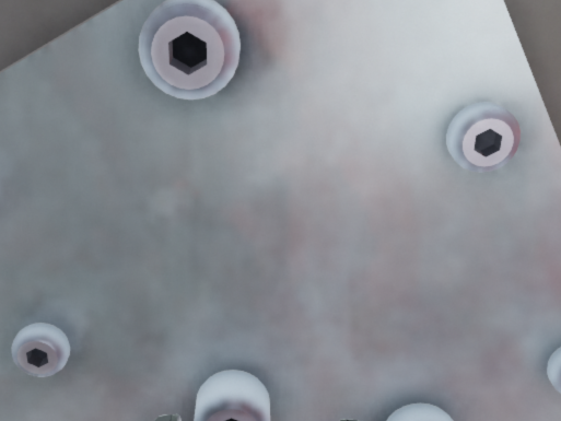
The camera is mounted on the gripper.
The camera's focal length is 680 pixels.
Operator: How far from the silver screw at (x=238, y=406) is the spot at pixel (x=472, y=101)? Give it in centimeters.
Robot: 5.6 cm
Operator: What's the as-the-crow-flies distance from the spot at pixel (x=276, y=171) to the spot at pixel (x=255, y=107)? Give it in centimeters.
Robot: 1.0 cm
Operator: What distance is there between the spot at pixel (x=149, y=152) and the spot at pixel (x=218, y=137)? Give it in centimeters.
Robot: 1.0 cm
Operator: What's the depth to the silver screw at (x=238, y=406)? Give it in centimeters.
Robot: 10.3 cm
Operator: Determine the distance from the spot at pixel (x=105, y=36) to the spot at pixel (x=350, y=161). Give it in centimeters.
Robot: 3.7 cm
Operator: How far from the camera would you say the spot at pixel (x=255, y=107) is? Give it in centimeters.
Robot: 9.2 cm
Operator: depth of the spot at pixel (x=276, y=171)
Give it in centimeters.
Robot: 9.6 cm
